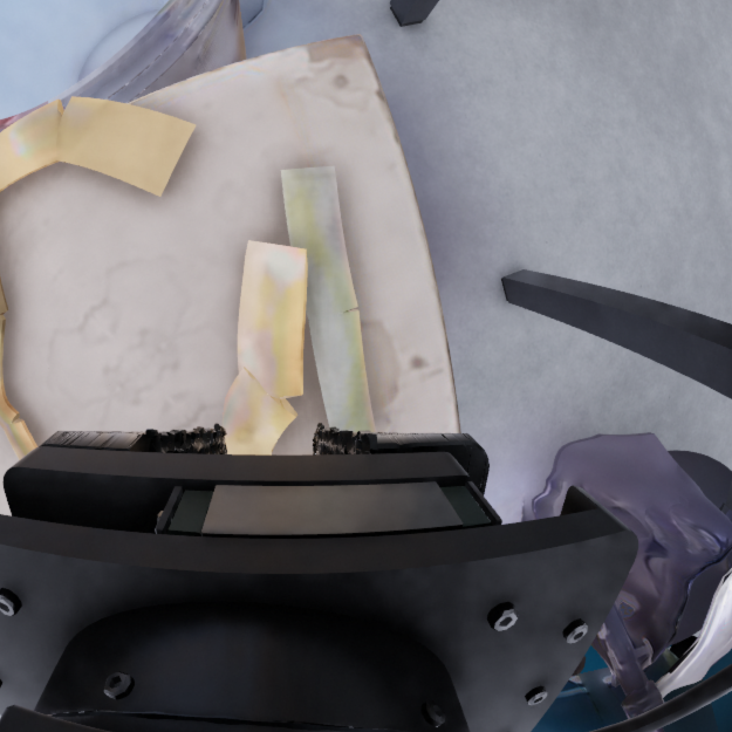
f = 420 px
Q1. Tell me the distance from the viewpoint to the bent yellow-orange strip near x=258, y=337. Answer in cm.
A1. 14.0

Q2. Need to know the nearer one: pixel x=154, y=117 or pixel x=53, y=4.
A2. pixel x=154, y=117

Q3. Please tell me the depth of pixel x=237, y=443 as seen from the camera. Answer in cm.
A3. 15.4

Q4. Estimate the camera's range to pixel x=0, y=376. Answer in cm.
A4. 12.3

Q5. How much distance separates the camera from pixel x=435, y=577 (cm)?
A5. 3.8

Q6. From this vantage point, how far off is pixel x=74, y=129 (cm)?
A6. 10.3

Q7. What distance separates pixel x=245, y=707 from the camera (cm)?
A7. 2.3

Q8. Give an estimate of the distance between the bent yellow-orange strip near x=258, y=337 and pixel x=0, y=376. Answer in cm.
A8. 11.2

